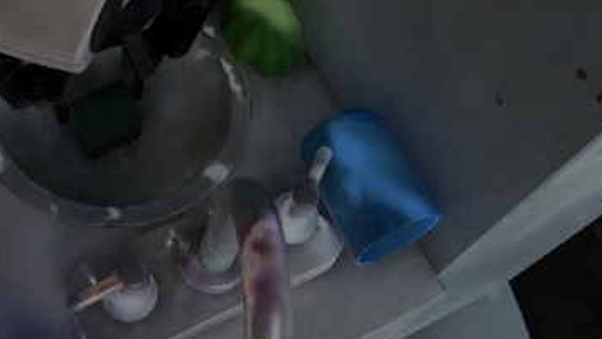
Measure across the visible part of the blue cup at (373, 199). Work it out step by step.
Actual size ≈ 9.1 cm
Opposite edges: (325, 118), (402, 247)
Size in the image = sqrt((402 - 325)^2 + (247 - 118)^2) = 150 px
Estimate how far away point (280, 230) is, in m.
0.368
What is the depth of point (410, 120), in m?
0.509
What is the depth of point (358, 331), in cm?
52.6
